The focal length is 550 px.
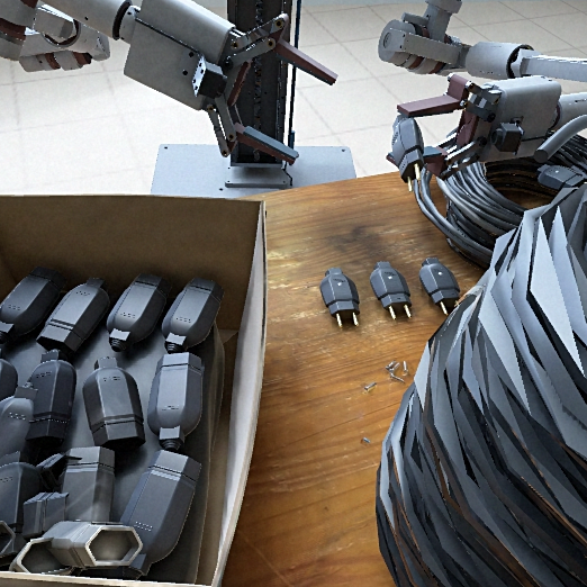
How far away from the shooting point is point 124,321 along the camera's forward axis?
0.508 m

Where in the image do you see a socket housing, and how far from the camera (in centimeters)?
(74, 312), 51.0 centimeters

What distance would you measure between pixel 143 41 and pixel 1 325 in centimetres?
29.6

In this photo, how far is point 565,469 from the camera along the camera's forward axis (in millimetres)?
247

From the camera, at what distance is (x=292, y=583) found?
0.465 meters

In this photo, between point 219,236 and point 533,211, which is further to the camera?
point 219,236

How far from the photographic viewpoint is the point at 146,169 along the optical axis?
2.153m

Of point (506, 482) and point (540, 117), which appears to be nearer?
point (506, 482)

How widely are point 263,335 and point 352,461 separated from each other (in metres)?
0.200

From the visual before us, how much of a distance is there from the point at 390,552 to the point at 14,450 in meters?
0.301

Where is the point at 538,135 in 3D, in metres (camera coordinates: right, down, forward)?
(0.282, -0.183, 0.653)

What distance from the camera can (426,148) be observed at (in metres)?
0.617

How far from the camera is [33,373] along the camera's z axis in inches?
18.30

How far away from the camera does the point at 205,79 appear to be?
0.494 m

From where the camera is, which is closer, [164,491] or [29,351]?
[164,491]

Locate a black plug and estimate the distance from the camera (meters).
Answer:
(409,170), 0.551 meters

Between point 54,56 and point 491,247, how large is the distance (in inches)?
27.31

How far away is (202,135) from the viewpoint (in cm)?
234.0

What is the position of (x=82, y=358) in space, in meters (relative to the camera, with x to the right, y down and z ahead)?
(-0.196, 0.060, 0.508)
